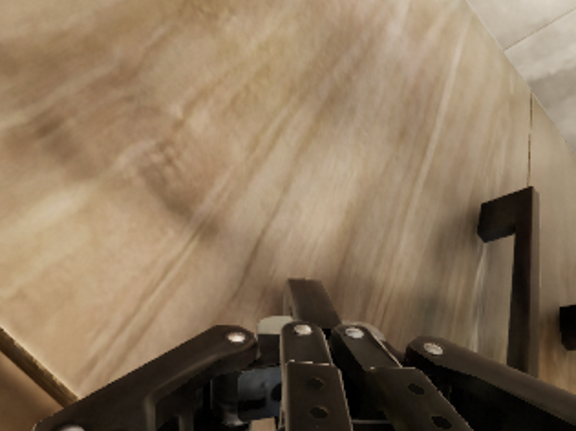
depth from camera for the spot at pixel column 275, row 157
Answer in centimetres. Depth: 20.7cm.
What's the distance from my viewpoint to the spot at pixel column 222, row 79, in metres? About 0.200m from the camera.
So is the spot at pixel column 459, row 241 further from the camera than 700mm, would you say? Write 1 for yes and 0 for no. 0
